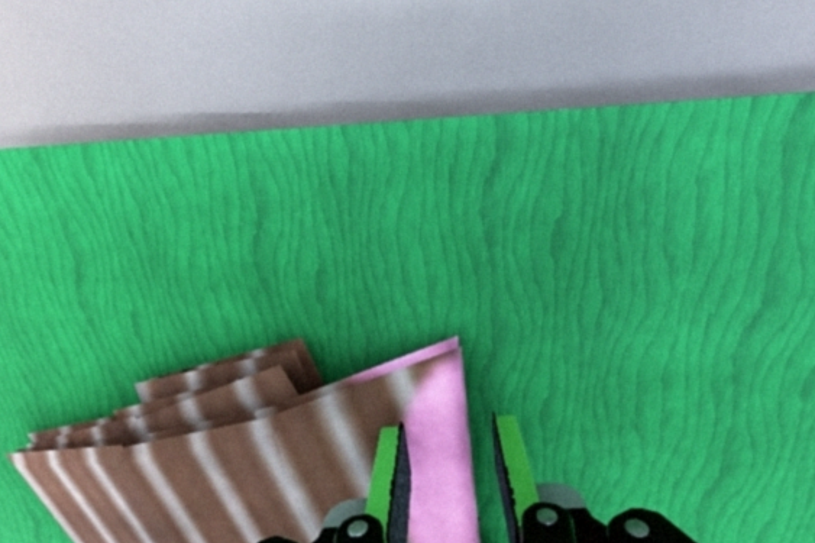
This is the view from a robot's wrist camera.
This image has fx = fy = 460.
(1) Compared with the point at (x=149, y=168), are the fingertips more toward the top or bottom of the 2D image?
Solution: bottom
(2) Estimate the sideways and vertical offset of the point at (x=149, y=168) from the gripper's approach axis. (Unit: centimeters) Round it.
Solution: left: 10 / up: 9
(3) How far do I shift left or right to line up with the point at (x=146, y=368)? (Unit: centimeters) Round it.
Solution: left: 13
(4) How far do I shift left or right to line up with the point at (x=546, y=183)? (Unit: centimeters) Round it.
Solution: right: 3
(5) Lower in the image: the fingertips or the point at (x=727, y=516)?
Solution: the point at (x=727, y=516)
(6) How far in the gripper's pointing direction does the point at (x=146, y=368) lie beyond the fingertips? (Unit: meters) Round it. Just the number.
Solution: 0.04
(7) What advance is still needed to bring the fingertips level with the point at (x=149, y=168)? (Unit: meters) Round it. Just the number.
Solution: 0.03
